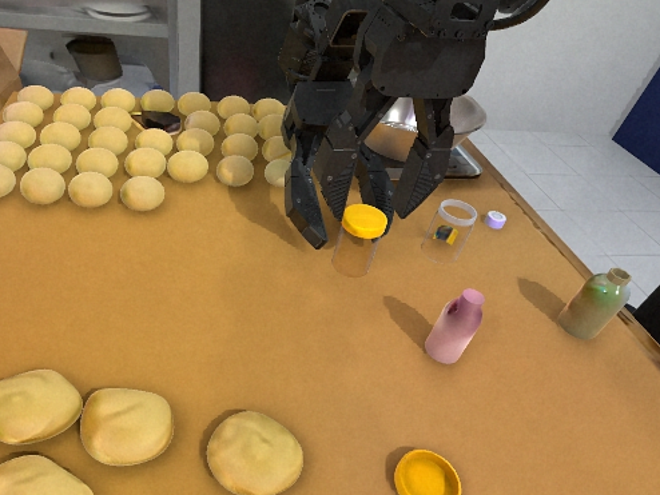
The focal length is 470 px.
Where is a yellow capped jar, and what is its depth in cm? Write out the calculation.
Location: (350, 247)
Edges: (335, 248), (372, 259)
Span in pixels = √((372 − 335)² + (259 − 248)²) = 39 px
Real span ≈ 3.9 cm
Distance = focal length × real span ÷ span in pixels = 470 × 3.9 ÷ 39 = 47.0 cm
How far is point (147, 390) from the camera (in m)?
0.379
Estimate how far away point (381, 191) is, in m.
0.515
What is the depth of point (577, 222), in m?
2.015
